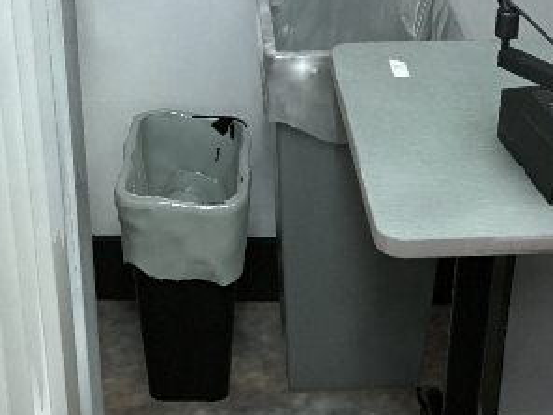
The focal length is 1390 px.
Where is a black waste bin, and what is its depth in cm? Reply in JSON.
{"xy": [200, 204], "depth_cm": 239.6}
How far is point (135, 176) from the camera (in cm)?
255.7
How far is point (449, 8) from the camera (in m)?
2.46
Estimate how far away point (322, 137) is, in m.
2.36
